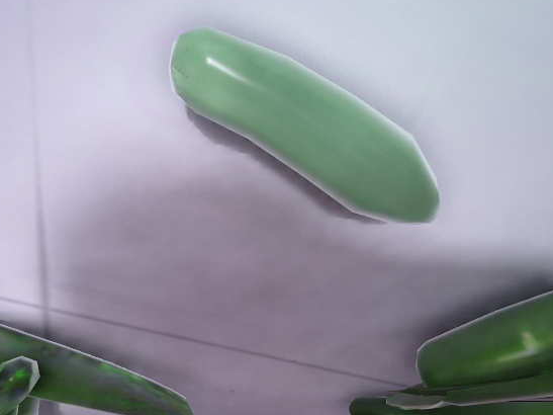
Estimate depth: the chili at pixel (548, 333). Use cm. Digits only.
7.7
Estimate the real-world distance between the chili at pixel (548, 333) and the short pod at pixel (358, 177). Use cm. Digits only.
7.0
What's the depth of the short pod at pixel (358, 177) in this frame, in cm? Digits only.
4.7
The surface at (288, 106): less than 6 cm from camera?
yes
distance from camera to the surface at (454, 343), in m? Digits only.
0.088
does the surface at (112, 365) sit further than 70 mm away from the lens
yes
